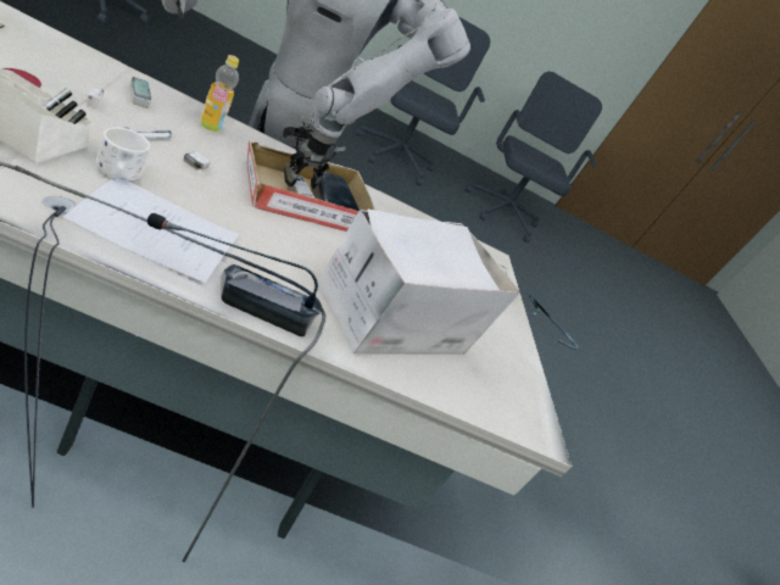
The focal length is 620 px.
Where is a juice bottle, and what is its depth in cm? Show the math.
Location: (226, 81)
Endpoints: (209, 130), (230, 65)
Apparent span = sqrt((230 - 209)**2 + (130 - 65)**2) = 68 px
Real span ~ 18.8 cm
Distance from the camera = focal length * real span / apparent span = 620 * 18.8 / 68 = 171.4 cm
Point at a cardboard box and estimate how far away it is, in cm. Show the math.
Location: (434, 324)
Endpoints: (321, 274), (503, 311)
Apparent span = sqrt((503 - 321)**2 + (311 - 274)**2) = 186 px
Real span ~ 42.1 cm
Distance from the camera = focal length * real span / apparent span = 620 * 42.1 / 186 = 140.3 cm
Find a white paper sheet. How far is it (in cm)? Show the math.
Location: (195, 254)
Endpoints: (72, 208), (214, 269)
Apparent span = sqrt((214 - 72)**2 + (269 - 208)**2) = 155 px
Real span ~ 29.9 cm
Distance from the camera = focal length * real span / apparent span = 620 * 29.9 / 155 = 119.6 cm
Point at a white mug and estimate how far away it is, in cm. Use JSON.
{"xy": [126, 155], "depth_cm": 134.1}
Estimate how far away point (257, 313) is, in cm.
125.4
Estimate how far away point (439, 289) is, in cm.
125.4
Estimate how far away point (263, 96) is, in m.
1.954
